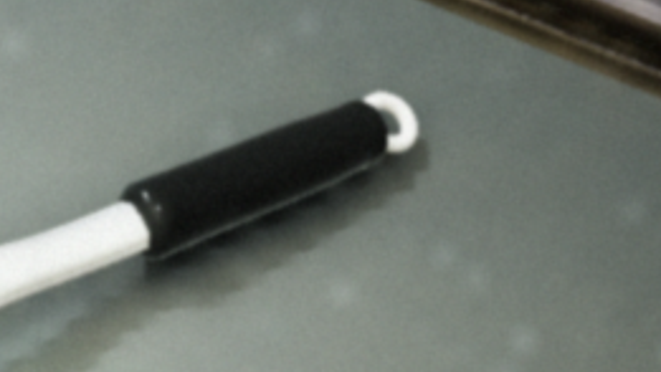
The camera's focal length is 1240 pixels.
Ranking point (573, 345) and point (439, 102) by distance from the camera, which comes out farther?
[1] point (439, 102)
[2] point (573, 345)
[1] point (439, 102)
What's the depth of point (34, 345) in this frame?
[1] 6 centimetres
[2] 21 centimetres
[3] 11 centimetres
[2] 21 centimetres
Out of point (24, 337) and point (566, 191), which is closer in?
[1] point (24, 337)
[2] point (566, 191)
[1] point (24, 337)
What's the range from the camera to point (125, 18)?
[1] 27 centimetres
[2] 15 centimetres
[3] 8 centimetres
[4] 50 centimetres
[1] 27 centimetres
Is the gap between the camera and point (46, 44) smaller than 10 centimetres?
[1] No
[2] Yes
[1] No
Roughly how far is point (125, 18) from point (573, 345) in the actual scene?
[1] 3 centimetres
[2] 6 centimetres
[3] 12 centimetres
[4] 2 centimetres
[3] 12 centimetres
